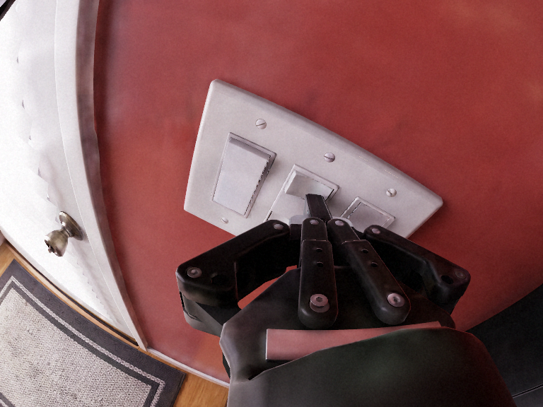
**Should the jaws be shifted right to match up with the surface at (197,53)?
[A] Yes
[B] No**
B

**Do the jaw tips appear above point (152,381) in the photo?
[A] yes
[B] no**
A

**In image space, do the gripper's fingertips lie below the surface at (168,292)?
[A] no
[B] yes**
A

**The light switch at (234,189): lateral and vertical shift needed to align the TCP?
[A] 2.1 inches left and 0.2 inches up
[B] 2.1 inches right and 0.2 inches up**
A

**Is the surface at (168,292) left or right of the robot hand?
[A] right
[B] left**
B

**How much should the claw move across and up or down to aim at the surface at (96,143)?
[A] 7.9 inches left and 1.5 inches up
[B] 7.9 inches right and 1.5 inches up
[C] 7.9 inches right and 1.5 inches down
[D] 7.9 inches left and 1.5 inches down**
A

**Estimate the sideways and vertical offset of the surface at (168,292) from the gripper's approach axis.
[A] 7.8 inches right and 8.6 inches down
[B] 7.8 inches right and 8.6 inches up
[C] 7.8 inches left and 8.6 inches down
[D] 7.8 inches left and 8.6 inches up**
C

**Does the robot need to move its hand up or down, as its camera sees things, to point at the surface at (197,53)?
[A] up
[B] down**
A

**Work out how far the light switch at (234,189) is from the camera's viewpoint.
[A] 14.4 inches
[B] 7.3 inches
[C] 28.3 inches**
B

